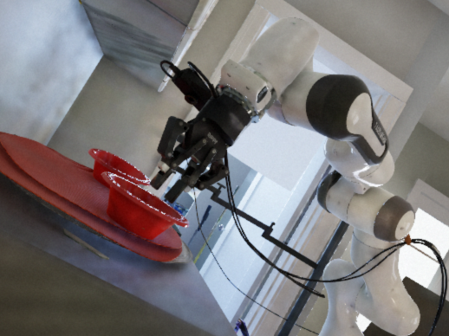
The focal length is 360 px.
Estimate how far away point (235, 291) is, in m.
2.09
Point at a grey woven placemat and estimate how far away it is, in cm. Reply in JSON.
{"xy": [184, 257], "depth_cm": 59.3}
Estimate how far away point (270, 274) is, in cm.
196.1
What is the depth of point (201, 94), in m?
0.61
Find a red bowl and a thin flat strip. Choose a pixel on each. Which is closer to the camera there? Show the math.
Red bowl: pixel (144, 210), depth ≈ 48.5 cm
Thin flat strip: pixel (92, 248), depth ≈ 42.4 cm
Depths: 42.4 < 48.5
Answer: thin flat strip
